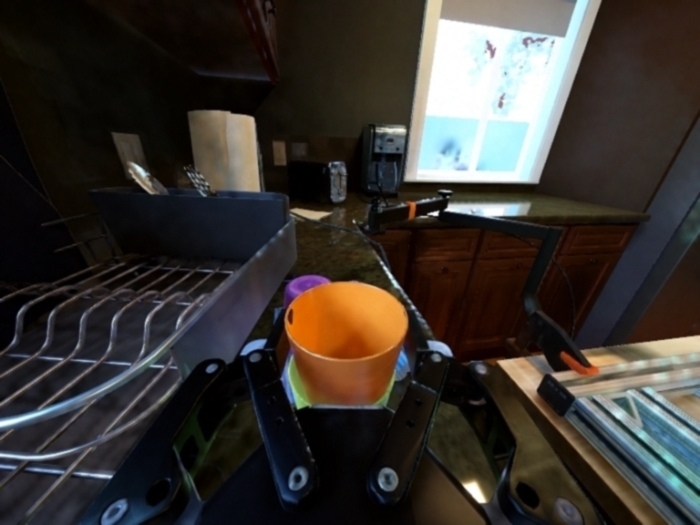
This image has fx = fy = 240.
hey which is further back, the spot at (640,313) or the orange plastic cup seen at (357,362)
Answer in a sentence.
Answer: Of the spot at (640,313) and the orange plastic cup seen at (357,362), the more distant from the viewpoint is the spot at (640,313).
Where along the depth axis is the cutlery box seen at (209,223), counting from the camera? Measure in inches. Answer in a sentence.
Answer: The cutlery box seen at (209,223) lies at roughly 15 inches from the camera.
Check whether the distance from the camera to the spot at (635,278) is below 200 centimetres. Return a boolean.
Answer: True
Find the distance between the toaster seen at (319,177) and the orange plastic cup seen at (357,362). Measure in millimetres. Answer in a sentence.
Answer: Measured in 3D, the distance from the toaster seen at (319,177) to the orange plastic cup seen at (357,362) is 984 millimetres.
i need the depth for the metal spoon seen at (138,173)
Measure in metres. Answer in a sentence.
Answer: In camera coordinates, the metal spoon seen at (138,173) has a depth of 0.35 metres.
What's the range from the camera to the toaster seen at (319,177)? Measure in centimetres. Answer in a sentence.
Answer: From the lens, the toaster seen at (319,177) is about 100 centimetres away.
